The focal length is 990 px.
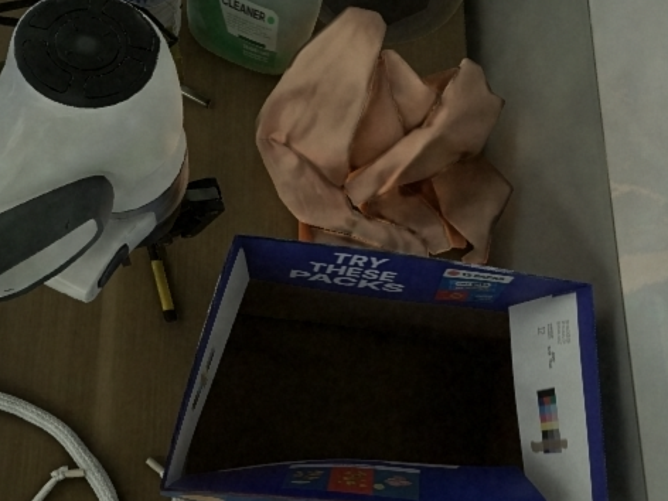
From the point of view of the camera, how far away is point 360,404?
83.7 centimetres

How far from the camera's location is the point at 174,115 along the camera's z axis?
20.84 inches

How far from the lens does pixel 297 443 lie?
0.819 meters

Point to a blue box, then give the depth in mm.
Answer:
[484,354], 860 mm

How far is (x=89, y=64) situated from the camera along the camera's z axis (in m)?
0.475

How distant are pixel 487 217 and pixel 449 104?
0.109 metres

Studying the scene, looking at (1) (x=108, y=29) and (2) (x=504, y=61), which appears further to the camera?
(2) (x=504, y=61)

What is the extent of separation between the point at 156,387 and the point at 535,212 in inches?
13.67

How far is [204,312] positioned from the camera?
2.783 feet

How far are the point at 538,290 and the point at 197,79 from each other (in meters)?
0.406

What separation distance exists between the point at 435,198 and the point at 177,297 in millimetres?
245

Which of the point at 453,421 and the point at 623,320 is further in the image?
the point at 453,421

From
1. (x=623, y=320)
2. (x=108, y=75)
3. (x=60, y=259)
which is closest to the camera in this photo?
(x=108, y=75)

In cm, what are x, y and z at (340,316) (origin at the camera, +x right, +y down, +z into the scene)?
(0.5, 5.4, 82.1)

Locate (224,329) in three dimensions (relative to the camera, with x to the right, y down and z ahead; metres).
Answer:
(-0.072, 0.051, 0.657)

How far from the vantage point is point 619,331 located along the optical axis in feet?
2.157

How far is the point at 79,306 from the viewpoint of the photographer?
0.836 m

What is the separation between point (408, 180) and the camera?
83.4 cm

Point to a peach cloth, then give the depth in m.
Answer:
[333, 88], 0.795 m
